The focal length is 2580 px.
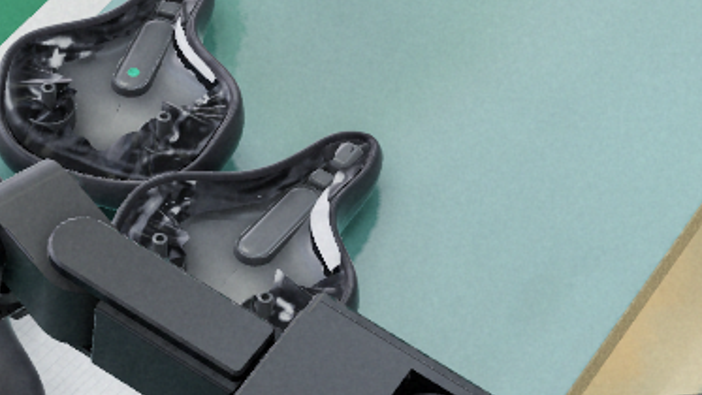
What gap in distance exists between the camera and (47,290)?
1574 mm

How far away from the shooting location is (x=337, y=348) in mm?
1541

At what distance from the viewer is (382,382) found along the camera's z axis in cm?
153.2

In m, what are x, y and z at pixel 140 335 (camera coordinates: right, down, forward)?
(-0.126, 0.083, 1.549)

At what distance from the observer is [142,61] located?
6.529 ft

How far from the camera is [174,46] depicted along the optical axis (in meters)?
2.00

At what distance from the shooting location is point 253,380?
152.6 cm

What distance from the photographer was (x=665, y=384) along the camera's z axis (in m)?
2.08

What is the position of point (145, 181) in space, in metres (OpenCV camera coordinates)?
(-0.149, -0.012, 1.881)

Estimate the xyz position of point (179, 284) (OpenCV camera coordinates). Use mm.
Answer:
(-103, 53, 1562)

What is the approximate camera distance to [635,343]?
2106mm

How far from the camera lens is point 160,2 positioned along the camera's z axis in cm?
204.1

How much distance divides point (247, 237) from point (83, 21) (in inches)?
9.43
